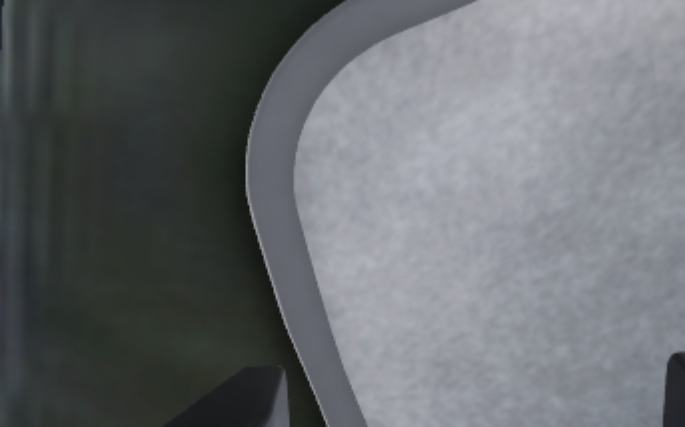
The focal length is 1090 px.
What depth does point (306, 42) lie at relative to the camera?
164mm

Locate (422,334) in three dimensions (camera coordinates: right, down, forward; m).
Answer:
(0.014, 0.021, 0.190)

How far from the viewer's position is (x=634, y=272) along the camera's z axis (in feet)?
0.603

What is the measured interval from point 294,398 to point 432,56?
7.3cm

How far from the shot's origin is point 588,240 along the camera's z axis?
18.1cm

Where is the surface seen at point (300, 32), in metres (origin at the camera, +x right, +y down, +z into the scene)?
(-0.006, -0.028, 0.168)

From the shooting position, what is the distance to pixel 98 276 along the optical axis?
0.623 feet

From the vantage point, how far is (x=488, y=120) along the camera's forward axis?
17.0 cm

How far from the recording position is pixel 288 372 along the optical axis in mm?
200

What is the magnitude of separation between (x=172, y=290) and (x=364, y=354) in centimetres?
3.5

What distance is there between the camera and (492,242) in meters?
0.181

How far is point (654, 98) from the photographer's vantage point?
16.8 centimetres

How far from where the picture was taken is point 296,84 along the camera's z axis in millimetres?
166

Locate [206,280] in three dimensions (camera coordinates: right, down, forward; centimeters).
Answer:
(-2.4, 1.2, 19.0)

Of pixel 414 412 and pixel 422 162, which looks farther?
pixel 414 412

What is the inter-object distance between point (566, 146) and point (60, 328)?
0.094 metres

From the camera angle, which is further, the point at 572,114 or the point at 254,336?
the point at 254,336

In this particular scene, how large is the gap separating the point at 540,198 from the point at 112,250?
0.073m

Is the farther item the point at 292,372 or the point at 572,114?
the point at 292,372
